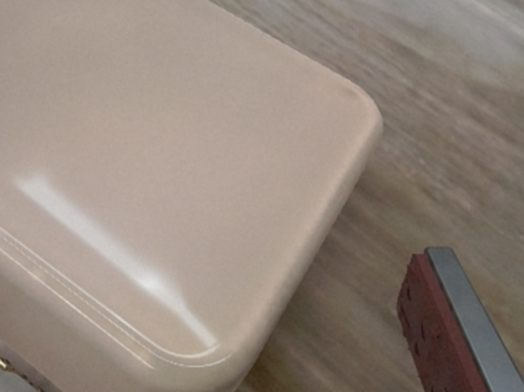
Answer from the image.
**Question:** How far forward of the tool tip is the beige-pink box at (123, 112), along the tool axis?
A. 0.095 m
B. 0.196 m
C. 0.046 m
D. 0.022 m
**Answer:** D.

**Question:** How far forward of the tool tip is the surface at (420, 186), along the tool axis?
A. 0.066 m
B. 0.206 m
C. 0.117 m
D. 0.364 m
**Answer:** A.

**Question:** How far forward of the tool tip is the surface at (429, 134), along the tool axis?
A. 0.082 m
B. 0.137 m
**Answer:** A.

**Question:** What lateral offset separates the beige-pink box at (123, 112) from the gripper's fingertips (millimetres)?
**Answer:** 11 mm to the left

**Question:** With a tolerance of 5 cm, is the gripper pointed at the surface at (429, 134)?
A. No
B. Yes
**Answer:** A.

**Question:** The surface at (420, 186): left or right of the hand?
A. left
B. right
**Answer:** B.

